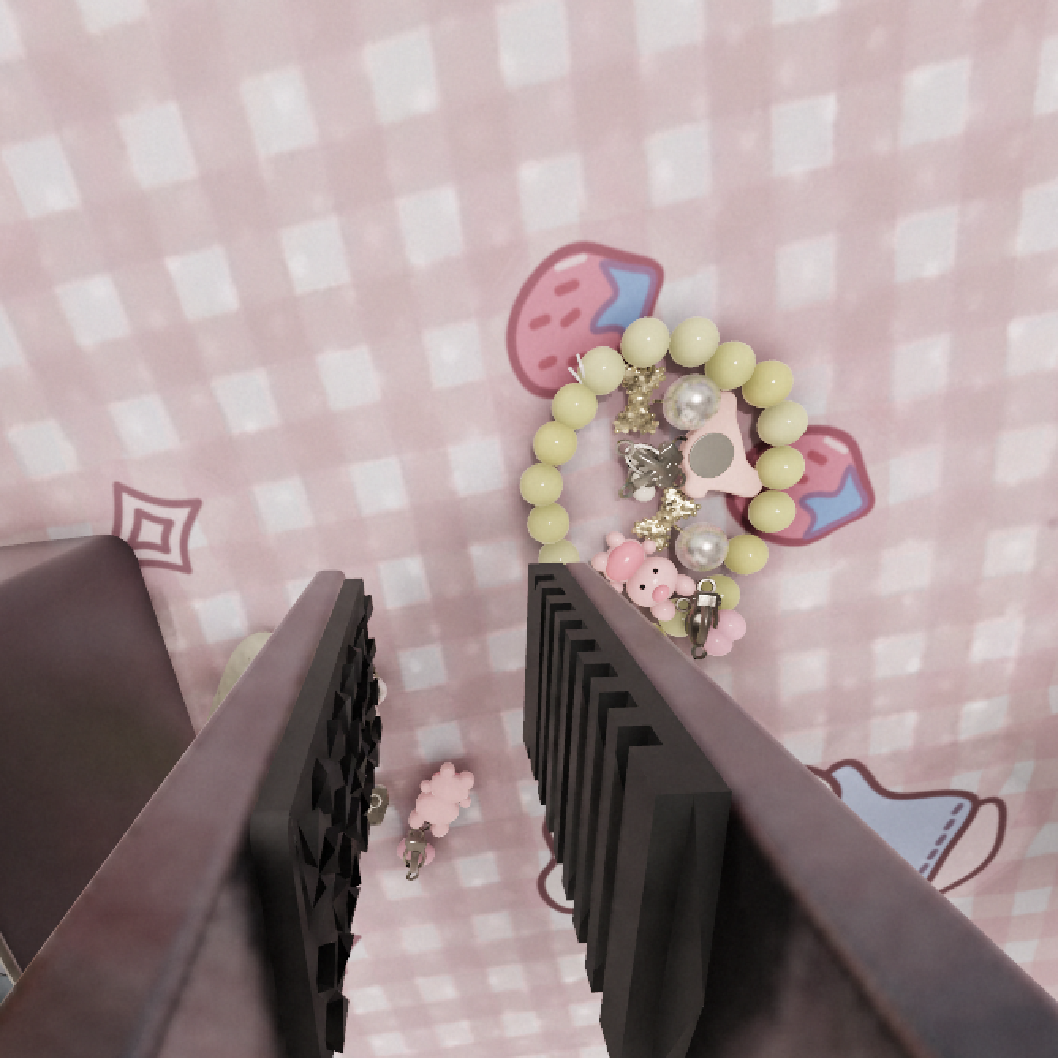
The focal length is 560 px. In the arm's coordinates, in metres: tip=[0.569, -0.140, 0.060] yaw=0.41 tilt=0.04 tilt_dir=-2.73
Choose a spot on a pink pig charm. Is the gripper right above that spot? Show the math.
Pink pig charm: pixel (657, 582)
Going straight down, the gripper lands at: (450, 518)
Error right in the image ~ 0.047 m
Error up in the image ~ -0.013 m
Image right, in the arm's axes = (cos(yaw), sin(yaw)) = (cos(0.41), sin(0.41)) = (0.917, 0.399)
Image up, in the arm's axes = (-sin(yaw), cos(yaw)) = (-0.399, 0.917)
Move = error right * image right + error up * image up = 0.047 * (0.917, 0.399) + (-0.013) * (-0.399, 0.917) = (0.048, 0.007) m
Goal = tip + move = (0.569, -0.140) + (0.048, 0.007) = (0.617, -0.133) m
Distance to move = sqrt(0.048**2 + 0.007**2) = 0.049 m
Lined up (within 0.02 m)? 0.049 >= 0.02, so no
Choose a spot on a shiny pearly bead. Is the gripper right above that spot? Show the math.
Shiny pearly bead: pixel (691, 392)
Going straight down, the gripper lands at: (450, 518)
Error right in the image ~ 0.050 m
Error up in the image ~ 0.028 m
Image right, in the arm's axes = (cos(yaw), sin(yaw)) = (cos(0.41), sin(0.41)) = (0.917, 0.399)
Image up, in the arm's axes = (-sin(yaw), cos(yaw)) = (-0.399, 0.917)
Move = error right * image right + error up * image up = 0.050 * (0.917, 0.399) + 0.028 * (-0.399, 0.917) = (0.035, 0.046) m
Goal = tip + move = (0.569, -0.140) + (0.035, 0.046) = (0.604, -0.094) m
Distance to move = sqrt(0.035**2 + 0.046**2) = 0.058 m
Lined up (within 0.02 m)? 0.058 >= 0.02, so no
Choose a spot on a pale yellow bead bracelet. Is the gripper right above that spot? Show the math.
Pale yellow bead bracelet: pixel (650, 347)
Going straight down, the gripper lands at: (450, 518)
Error right in the image ~ 0.041 m
Error up in the image ~ 0.037 m
Image right, in the arm's axes = (cos(yaw), sin(yaw)) = (cos(0.41), sin(0.41)) = (0.917, 0.399)
Image up, in the arm's axes = (-sin(yaw), cos(yaw)) = (-0.399, 0.917)
Move = error right * image right + error up * image up = 0.041 * (0.917, 0.399) + 0.037 * (-0.399, 0.917) = (0.023, 0.050) m
Goal = tip + move = (0.569, -0.140) + (0.023, 0.050) = (0.592, -0.090) m
Distance to move = sqrt(0.023**2 + 0.050**2) = 0.055 m
Lined up (within 0.02 m)? 0.055 >= 0.02, so no
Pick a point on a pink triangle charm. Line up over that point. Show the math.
Pink triangle charm: pixel (714, 442)
Going straight down, the gripper lands at: (450, 518)
Error right in the image ~ 0.059 m
Error up in the image ~ 0.017 m
Image right, in the arm's axes = (cos(yaw), sin(yaw)) = (cos(0.41), sin(0.41)) = (0.917, 0.399)
Image up, in the arm's axes = (-sin(yaw), cos(yaw)) = (-0.399, 0.917)
Move = error right * image right + error up * image up = 0.059 * (0.917, 0.399) + 0.017 * (-0.399, 0.917) = (0.047, 0.039) m
Goal = tip + move = (0.569, -0.140) + (0.047, 0.039) = (0.616, -0.101) m
Distance to move = sqrt(0.047**2 + 0.039**2) = 0.061 m
Lined up already (within 0.02 m)? 0.061 >= 0.02, so no
